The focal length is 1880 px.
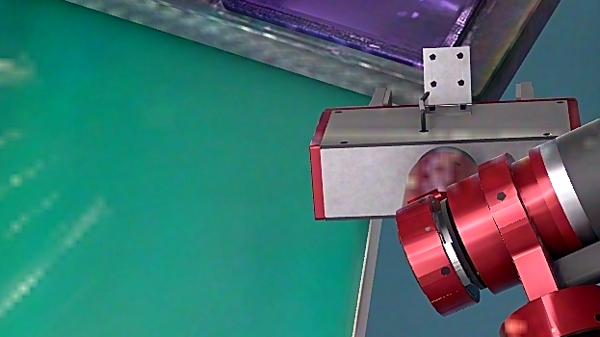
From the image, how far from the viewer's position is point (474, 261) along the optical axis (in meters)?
0.879

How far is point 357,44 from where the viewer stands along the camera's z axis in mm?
1200

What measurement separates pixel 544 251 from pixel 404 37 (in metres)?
0.353

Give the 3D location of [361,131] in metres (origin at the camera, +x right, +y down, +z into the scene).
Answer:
(0.035, -0.021, 1.058)

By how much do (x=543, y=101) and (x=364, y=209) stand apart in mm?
132

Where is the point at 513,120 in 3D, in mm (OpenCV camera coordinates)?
(120, -27, 1057)

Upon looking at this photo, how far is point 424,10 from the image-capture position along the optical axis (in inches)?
47.69

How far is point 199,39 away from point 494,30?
0.203m

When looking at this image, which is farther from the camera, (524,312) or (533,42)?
(533,42)

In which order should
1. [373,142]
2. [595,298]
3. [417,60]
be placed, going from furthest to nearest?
1. [417,60]
2. [373,142]
3. [595,298]

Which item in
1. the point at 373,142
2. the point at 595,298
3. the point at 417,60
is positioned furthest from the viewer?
the point at 417,60

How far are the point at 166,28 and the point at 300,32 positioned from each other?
10.9 cm

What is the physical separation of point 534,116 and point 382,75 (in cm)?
16.1

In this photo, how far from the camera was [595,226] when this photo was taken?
870 mm

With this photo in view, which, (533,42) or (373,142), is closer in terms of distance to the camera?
(373,142)

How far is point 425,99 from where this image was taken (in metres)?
1.091

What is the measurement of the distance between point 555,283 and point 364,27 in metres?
0.382

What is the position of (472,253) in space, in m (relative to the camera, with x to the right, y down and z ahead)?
(0.080, 0.040, 0.878)

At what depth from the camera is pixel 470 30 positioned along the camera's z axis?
1.206 metres

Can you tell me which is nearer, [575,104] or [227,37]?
[575,104]

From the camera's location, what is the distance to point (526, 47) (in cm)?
122.1

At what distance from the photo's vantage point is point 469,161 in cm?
100.4

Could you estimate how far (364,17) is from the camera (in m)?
1.213
